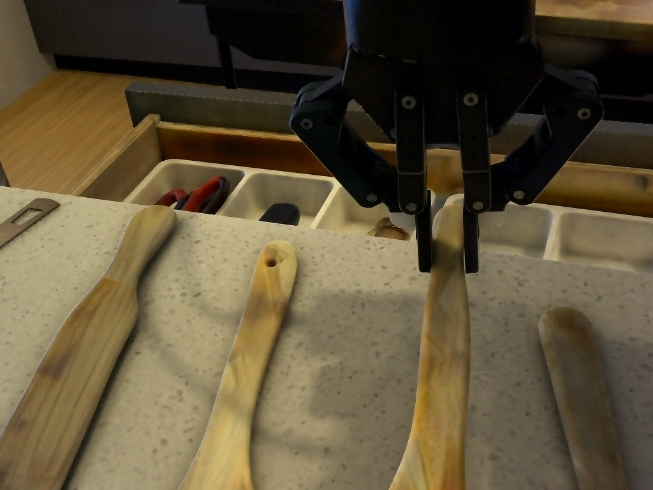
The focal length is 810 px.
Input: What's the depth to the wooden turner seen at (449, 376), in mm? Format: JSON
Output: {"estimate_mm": 339}
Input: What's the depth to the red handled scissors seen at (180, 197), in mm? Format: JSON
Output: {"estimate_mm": 778}
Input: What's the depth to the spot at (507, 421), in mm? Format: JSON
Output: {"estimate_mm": 379}
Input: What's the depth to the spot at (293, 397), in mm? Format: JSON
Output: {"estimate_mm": 401}
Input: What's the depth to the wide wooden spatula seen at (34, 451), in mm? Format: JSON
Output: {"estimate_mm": 374}
